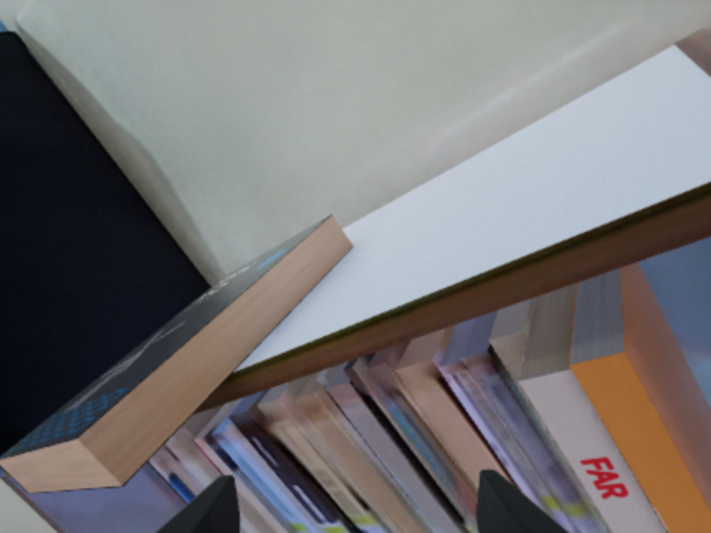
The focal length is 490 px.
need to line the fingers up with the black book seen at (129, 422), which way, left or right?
That's left.
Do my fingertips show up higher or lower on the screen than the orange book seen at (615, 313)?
In the image, the fingertips appear lower than the orange book seen at (615, 313).
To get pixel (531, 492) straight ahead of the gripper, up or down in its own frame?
To aim directly at pixel (531, 492), the end effector must shift, in its own frame, down.
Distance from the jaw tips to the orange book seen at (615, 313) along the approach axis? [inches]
Approx. 5.3 inches.
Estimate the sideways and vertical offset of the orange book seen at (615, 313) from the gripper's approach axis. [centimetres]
To center the orange book seen at (615, 313) on the tool axis, the gripper moves 12.6 centimetres to the right and 2.0 centimetres down.
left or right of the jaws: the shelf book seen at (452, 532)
Right, judging by the image.
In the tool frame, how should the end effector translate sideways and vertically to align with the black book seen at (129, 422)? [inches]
The sideways and vertical offset from the gripper's axis to the black book seen at (129, 422) is 3.7 inches to the left and 1.9 inches down.
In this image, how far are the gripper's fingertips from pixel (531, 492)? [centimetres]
The gap is 28.7 centimetres.
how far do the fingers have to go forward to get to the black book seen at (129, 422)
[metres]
0.089 metres.
